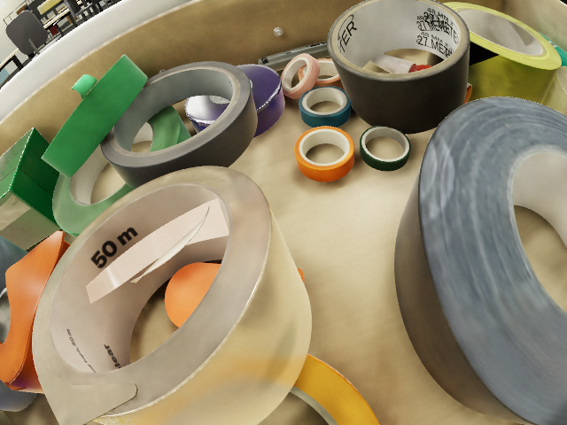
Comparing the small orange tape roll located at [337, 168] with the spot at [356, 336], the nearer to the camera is the spot at [356, 336].
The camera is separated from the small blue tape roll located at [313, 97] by 7.3 in.
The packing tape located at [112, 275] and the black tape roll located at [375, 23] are 8.5 in apart.
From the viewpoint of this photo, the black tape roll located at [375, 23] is 6.4 in away.
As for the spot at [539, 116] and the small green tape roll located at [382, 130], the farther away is the small green tape roll located at [382, 130].
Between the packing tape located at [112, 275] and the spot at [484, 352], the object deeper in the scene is the packing tape located at [112, 275].
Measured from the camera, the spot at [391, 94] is 5.2 in away.
